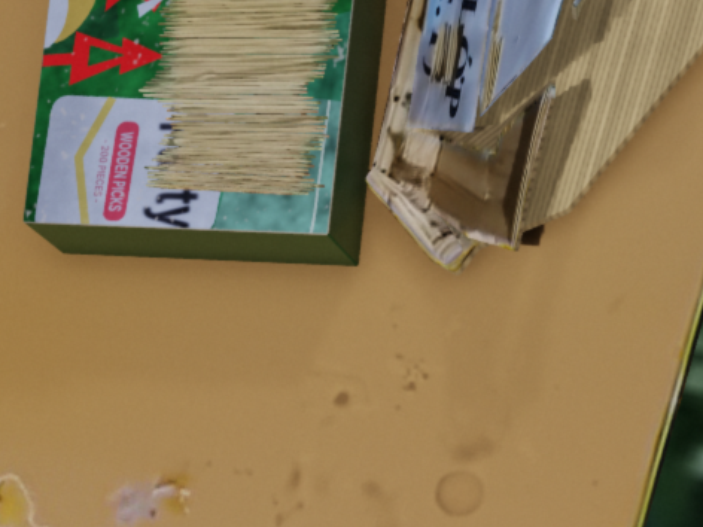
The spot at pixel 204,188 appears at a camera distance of 1065 millimeters.
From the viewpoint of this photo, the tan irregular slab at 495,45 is 1029 millimeters away.
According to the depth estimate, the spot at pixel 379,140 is 1093 millimeters from the camera.
